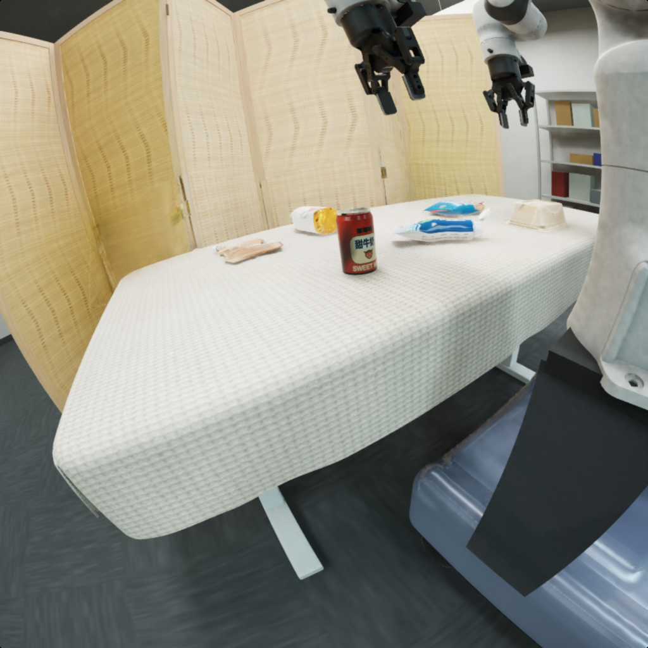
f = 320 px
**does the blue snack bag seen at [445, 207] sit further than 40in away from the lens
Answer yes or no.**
No

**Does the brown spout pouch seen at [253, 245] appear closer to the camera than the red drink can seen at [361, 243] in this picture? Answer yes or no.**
No

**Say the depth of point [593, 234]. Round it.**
About 21in from the camera.

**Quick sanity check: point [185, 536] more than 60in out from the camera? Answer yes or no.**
No

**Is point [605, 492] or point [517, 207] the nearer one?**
Point [605, 492] is nearer the lens.

